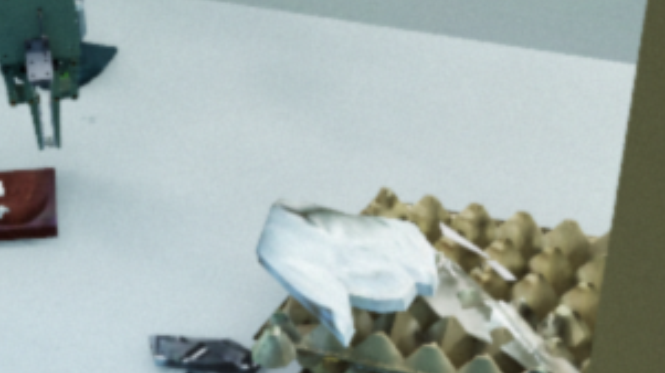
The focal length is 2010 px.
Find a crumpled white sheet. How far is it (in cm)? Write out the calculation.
Location: (321, 274)
Opposite edges: (258, 260), (435, 294)
Apparent size = √((435 - 258)² + (294 - 260)²) = 180 px
Actual size ≈ 17.2 cm
Distance = focal length · actual size / apparent size = 2010 · 17.2 / 180 = 192.1 cm
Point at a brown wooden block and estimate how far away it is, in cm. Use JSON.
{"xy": [25, 193], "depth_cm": 230.8}
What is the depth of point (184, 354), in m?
2.122
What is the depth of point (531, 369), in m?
1.861
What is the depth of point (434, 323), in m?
1.986
